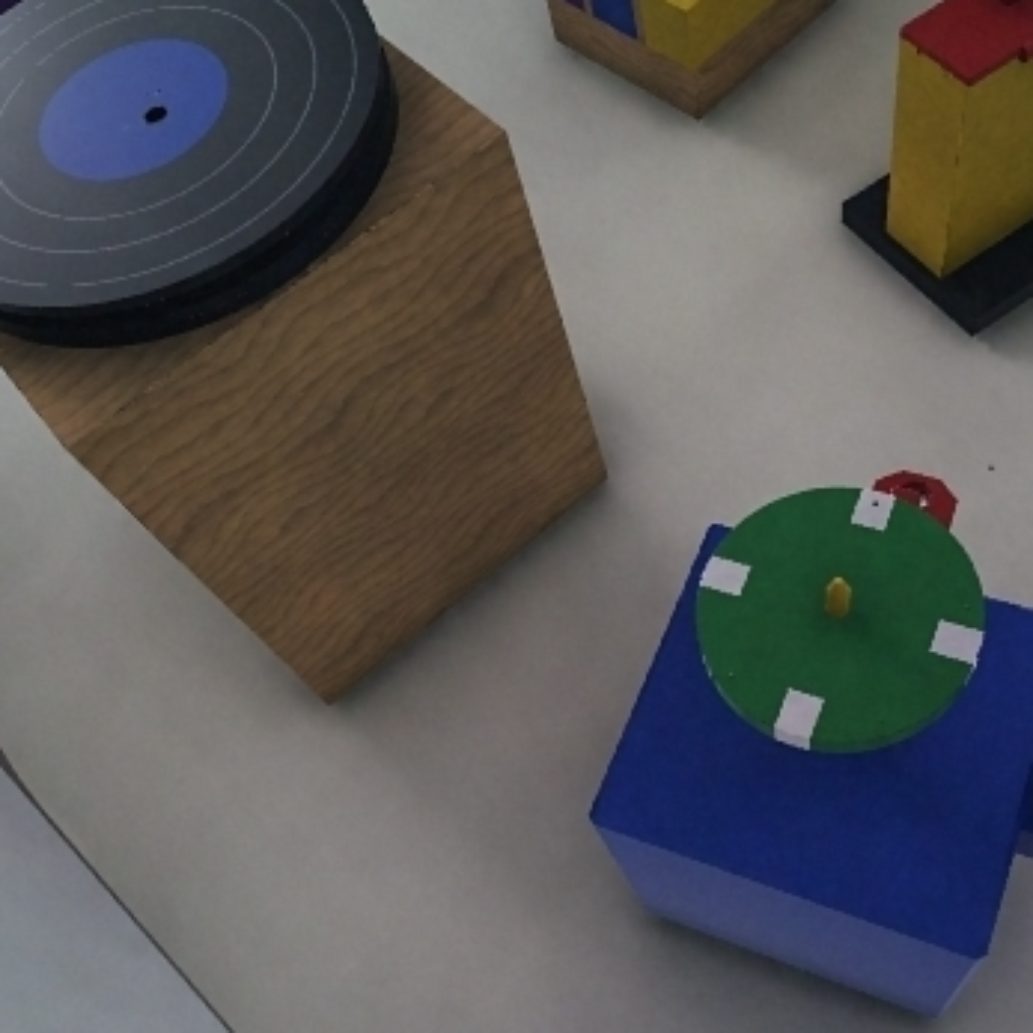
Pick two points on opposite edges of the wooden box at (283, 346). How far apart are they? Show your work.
Real size: about 15.3 cm
Opposite edges: (107, 488), (514, 162)
Size in pixels = sqrt((514 - 107)^2 + (488 - 162)^2) = 521 px
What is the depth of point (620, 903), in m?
0.424
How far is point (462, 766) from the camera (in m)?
0.455
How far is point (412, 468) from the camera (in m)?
0.410
